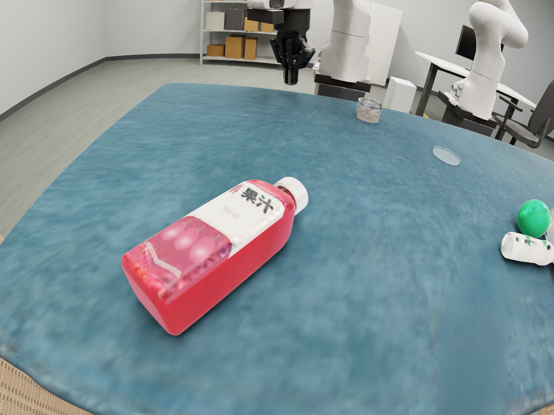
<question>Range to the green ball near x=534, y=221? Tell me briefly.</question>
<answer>The green ball near x=534, y=221 sits 12.5 inches from the camera.</answer>
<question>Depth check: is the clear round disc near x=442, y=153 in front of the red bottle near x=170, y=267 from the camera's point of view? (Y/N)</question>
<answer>N.</answer>
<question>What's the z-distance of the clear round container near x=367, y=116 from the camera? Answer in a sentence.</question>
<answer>Seen from the camera, the clear round container near x=367, y=116 lies at a depth of 22.5 inches.</answer>
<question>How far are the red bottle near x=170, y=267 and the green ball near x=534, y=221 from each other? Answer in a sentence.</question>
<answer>Taking depth into account, the red bottle near x=170, y=267 and the green ball near x=534, y=221 are 19.3 inches apart.</answer>
